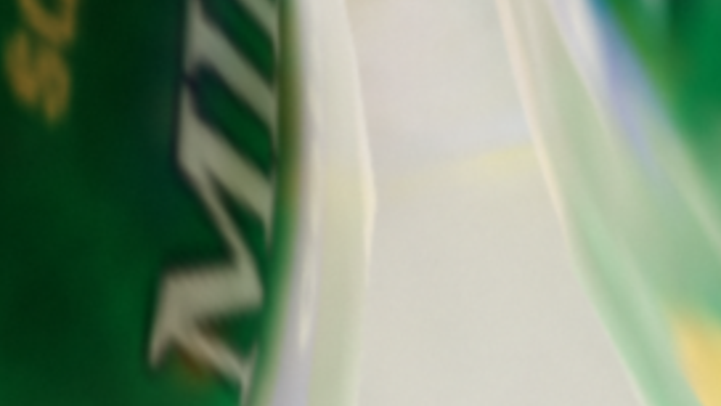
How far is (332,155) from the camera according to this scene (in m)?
0.170

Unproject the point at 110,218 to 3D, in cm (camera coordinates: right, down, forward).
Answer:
(-1.8, 0.1, 10.8)

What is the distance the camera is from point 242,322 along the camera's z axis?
0.126 metres

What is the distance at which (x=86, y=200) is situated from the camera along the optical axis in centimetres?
10.6

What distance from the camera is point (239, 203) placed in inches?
5.02

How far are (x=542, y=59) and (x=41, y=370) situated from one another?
95 millimetres

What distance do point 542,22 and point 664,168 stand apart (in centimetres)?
3.7

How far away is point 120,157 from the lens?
111 millimetres

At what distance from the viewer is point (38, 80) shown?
10.4 centimetres

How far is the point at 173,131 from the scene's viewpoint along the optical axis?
0.118 m

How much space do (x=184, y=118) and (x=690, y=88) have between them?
0.040m

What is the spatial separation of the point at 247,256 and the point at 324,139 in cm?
3.8

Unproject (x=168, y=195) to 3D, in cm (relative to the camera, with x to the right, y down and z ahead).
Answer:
(-1.4, -0.1, 11.6)

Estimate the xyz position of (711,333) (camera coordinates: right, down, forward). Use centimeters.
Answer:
(3.5, 1.3, 15.8)

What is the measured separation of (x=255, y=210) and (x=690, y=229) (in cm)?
4.3

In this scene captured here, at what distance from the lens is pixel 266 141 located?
0.135m

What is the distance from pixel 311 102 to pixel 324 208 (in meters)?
0.012

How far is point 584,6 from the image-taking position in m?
0.142
